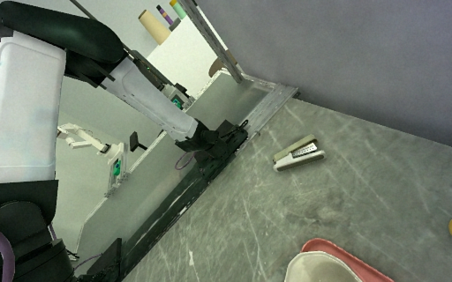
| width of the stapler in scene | 5.1 centimetres. |
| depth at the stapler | 35.3 centimetres. |
